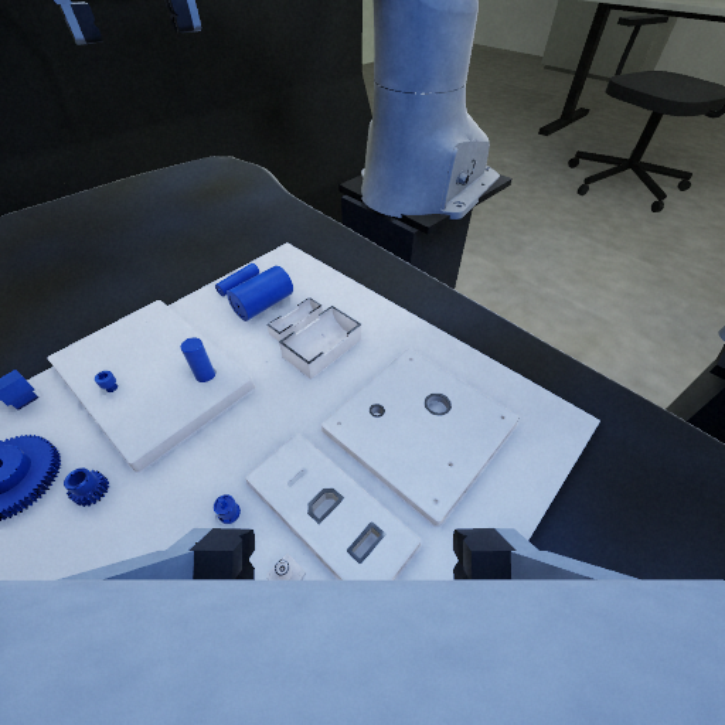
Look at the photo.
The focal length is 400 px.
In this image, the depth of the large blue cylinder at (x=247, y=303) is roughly 0.372 metres.
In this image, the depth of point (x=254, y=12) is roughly 1.112 metres.
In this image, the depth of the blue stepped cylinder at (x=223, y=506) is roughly 0.255 metres.
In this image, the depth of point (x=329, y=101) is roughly 1.415 metres.
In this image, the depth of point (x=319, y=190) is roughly 1.467 metres.
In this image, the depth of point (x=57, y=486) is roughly 0.280 metres.
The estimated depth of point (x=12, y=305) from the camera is 0.418 metres.
